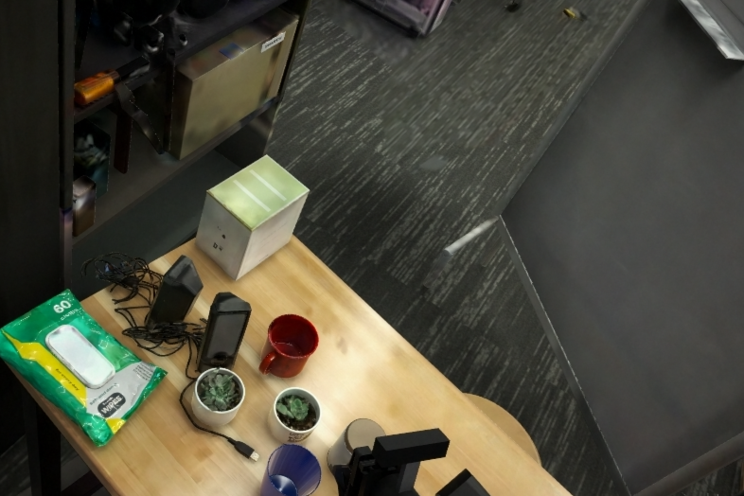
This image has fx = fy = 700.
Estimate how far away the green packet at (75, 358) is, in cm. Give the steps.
Actual size: about 24.6 cm
Endpoints: (25, 313), (134, 411)
Apparent size = sqrt((134 - 25)^2 + (411 - 313)^2) = 147 px
Depth = focal length * actual size / apparent size = 700 * 24.6 / 147 = 117.1 cm
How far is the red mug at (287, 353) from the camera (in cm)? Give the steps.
Actual size: about 11.1 cm
Endpoints: (280, 377), (299, 316)
Apparent size = sqrt((299 - 280)^2 + (377 - 316)^2) = 64 px
Depth = focal length * actual size / apparent size = 700 * 11.1 / 64 = 121.4 cm
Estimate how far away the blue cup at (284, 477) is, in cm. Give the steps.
Actual size: about 8.2 cm
Endpoints: (265, 471), (315, 488)
Apparent size = sqrt((315 - 265)^2 + (488 - 471)^2) = 53 px
Depth = focal length * actual size / apparent size = 700 * 8.2 / 53 = 108.3 cm
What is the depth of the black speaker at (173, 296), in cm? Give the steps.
Actual size: about 6.7 cm
Endpoints: (158, 288), (193, 306)
Apparent size = sqrt((193 - 158)^2 + (306 - 288)^2) = 39 px
Depth = focal length * actual size / apparent size = 700 * 6.7 / 39 = 120.3 cm
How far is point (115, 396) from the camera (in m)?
1.106
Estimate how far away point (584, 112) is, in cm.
231.9
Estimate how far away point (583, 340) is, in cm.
231.4
